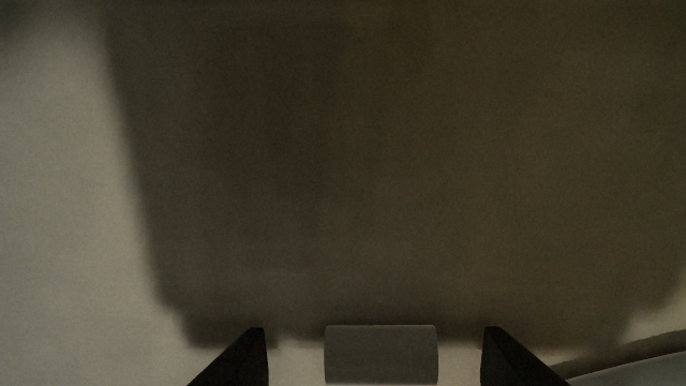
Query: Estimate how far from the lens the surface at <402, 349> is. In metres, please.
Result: approx. 0.114 m
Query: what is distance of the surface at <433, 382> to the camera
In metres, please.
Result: approx. 0.115 m
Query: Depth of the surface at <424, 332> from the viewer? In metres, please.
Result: approx. 0.116 m
